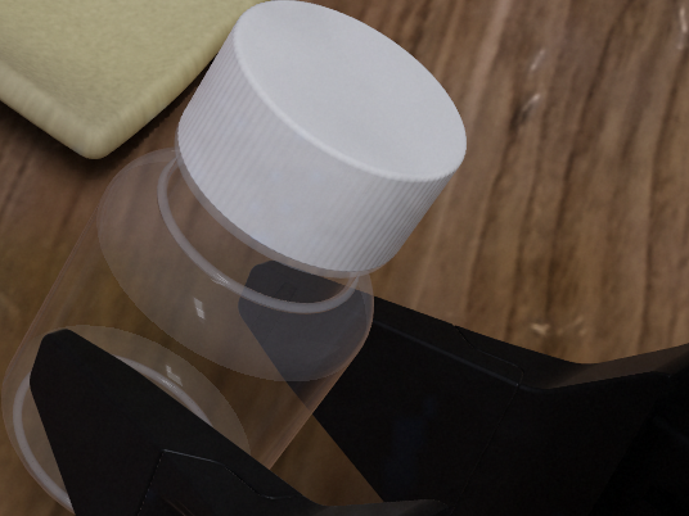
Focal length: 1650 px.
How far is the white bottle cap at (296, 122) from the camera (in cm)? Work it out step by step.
Physical size ~ 3.6 cm
Edge pixels: (210, 65), (428, 209)
Size in the image = sqrt((428 - 210)**2 + (209 - 65)**2) = 261 px
Distance from the camera = focal length * physical size / size in the image = 1650 * 3.6 / 261 = 22.8 cm
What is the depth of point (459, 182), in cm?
39.3
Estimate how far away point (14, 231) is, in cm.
37.9
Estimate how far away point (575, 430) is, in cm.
25.4
